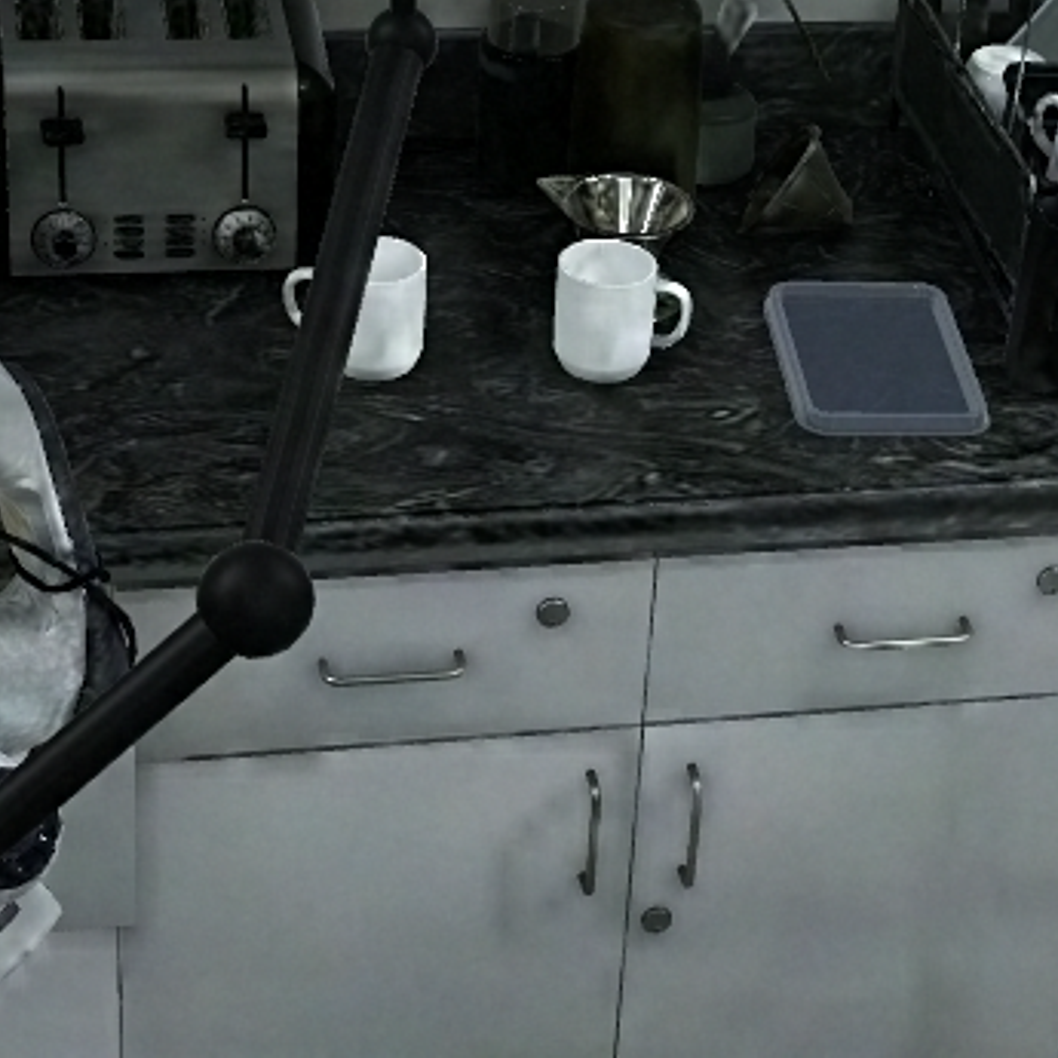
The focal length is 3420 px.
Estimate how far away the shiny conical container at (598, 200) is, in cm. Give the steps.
True size ≈ 11.9 cm
Opposite edges: (540, 185), (683, 224)
Size in pixels = √((683 − 540)² + (224 − 185)²) = 148 px
Depth = focal length × true size / size in pixels = 3420 × 11.9 / 148 = 275.0 cm
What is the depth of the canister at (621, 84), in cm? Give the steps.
True size ≈ 10.6 cm
Opposite edges: (573, 80), (702, 91)
Size in pixels = √((702 − 573)² + (91 − 80)²) = 129 px
Depth = focal length × true size / size in pixels = 3420 × 10.6 / 129 = 281.0 cm
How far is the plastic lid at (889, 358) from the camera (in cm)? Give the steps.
True size ≈ 15.2 cm
Opposite edges: (779, 358), (969, 358)
Size in pixels = 969 − 779 = 190 px
Depth = focal length × true size / size in pixels = 3420 × 15.2 / 190 = 273.6 cm
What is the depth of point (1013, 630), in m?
2.709
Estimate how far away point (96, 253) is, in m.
2.703
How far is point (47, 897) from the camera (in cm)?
214.7
